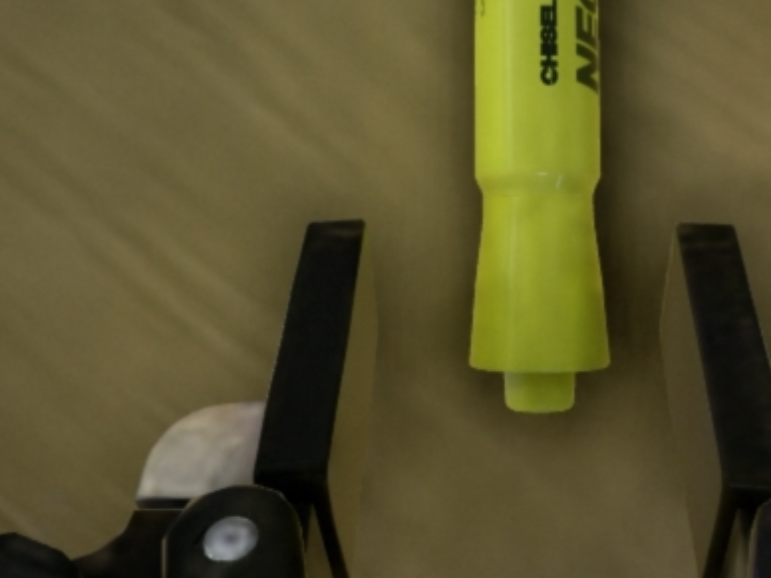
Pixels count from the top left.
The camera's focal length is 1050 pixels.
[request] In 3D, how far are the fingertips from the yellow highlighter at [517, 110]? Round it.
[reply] 2 cm
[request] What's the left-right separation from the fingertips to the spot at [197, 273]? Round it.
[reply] left: 5 cm
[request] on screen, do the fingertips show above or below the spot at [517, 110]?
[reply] below
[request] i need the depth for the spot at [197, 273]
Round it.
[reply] 15 cm
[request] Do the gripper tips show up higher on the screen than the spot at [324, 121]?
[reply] no
